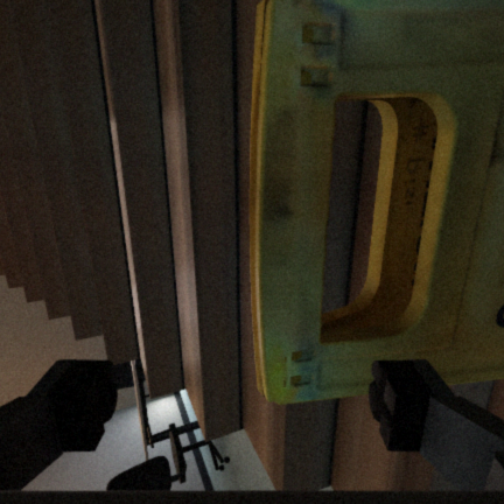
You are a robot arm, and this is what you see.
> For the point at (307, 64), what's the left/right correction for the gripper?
2.6 cm to the right
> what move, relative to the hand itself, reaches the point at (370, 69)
5.5 cm to the right, 9.6 cm up, 8.5 cm forward
